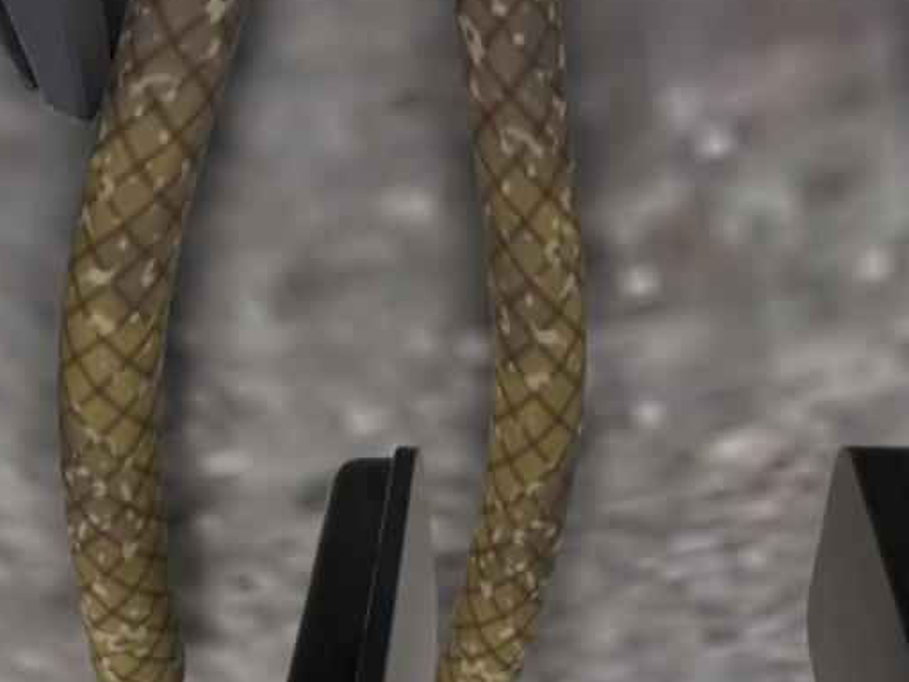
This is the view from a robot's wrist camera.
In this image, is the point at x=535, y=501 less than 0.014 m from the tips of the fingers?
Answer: No.
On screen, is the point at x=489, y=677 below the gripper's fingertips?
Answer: Yes.
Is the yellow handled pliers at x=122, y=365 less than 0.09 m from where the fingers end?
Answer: Yes.
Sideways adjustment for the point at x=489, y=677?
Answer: Left: 0.013 m.
